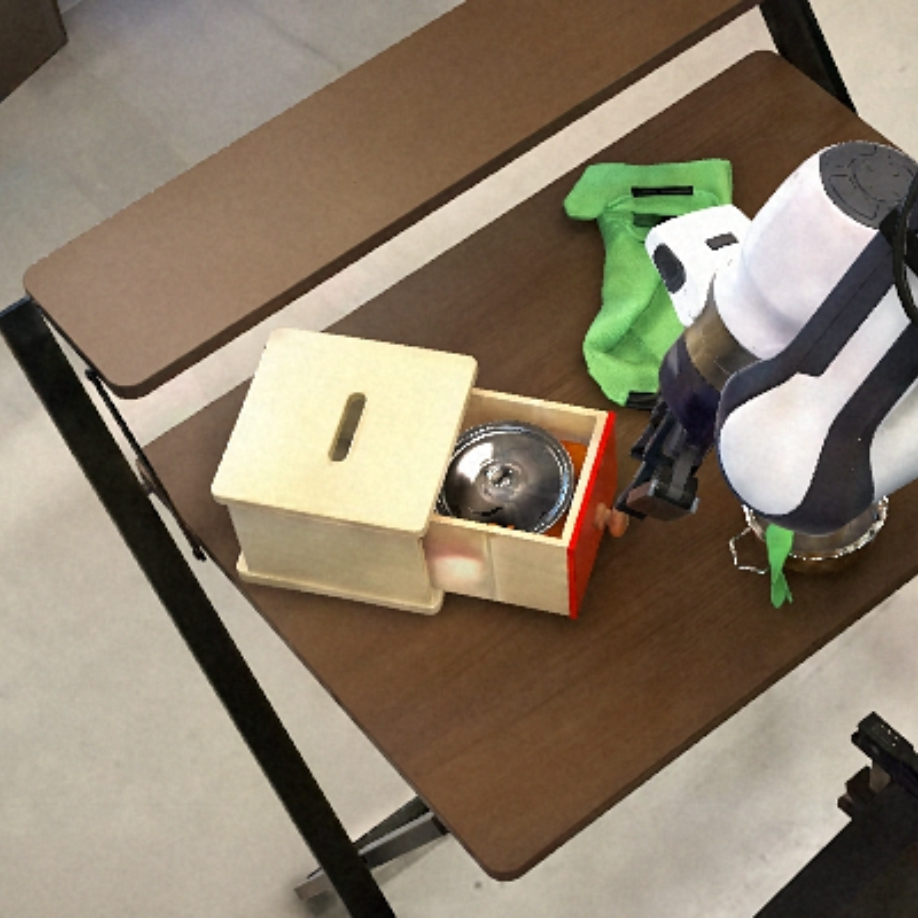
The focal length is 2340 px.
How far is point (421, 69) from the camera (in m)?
1.76
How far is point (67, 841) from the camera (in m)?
2.34
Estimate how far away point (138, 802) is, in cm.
236.2
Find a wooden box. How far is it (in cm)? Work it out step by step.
Position in the image: (375, 423)
Edges: (401, 610), (446, 353)
Size in the image = sqrt((446 - 401)**2 + (610 - 353)**2) = 261 px
Physical size ~ 18.0 cm
Distance = focal length * physical size / size in the image = 2340 * 18.0 / 261 = 161.4 cm
